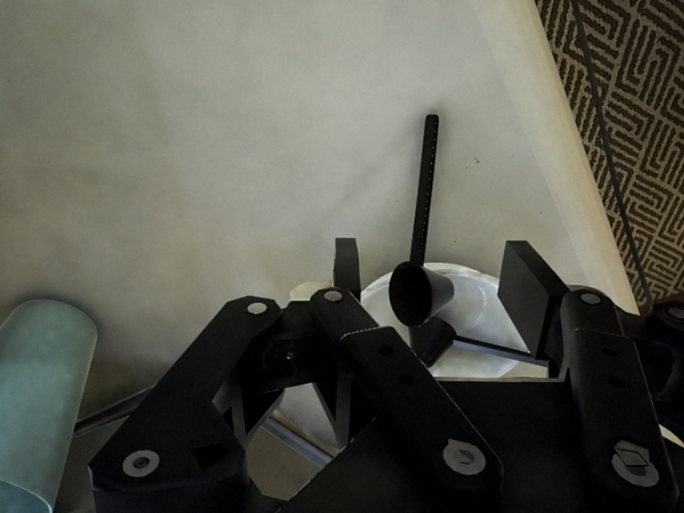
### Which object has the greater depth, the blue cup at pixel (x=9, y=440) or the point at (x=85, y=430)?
point at (x=85, y=430)

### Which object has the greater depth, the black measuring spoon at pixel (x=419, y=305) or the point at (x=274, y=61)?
black measuring spoon at pixel (x=419, y=305)

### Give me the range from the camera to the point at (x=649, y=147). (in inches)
51.8

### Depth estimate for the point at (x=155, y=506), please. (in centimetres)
7.5

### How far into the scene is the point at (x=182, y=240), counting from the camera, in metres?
0.319

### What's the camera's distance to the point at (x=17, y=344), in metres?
0.319

